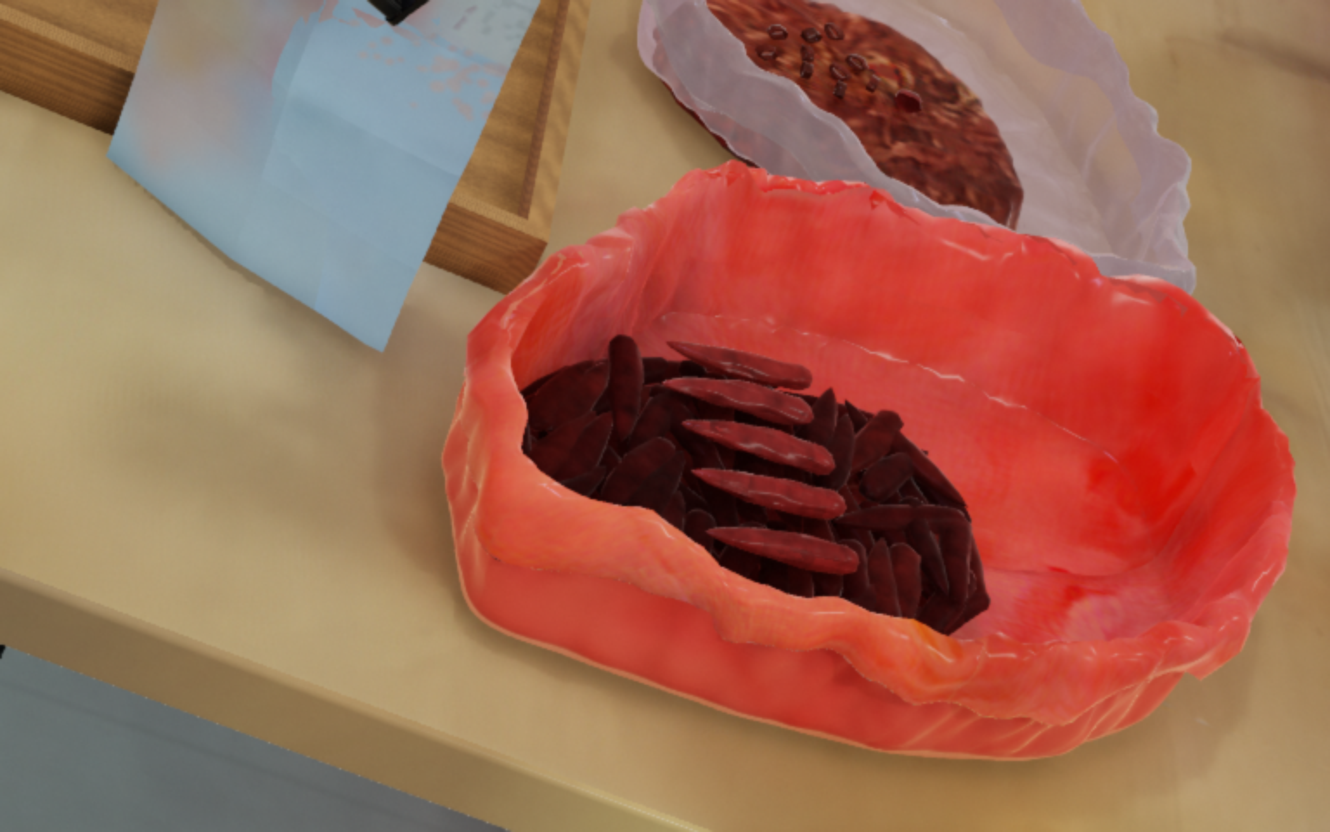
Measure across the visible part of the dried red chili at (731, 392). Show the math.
Physical size ≈ 4.4 cm
Opposite edges: (681, 377), (813, 417)
Size in the image = sqrt((813 - 681)^2 + (417 - 377)^2) = 138 px
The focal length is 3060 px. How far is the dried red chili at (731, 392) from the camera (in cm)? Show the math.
Distance from the camera = focal length * physical size / size in the image = 3060 * 4.4 / 138 = 97.6 cm
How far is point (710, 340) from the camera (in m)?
1.02
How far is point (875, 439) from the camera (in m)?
0.98
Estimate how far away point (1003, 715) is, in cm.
88.6
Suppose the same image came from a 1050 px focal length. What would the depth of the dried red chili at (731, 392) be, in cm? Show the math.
Distance from the camera = focal length * physical size / size in the image = 1050 * 4.4 / 138 = 33.5 cm
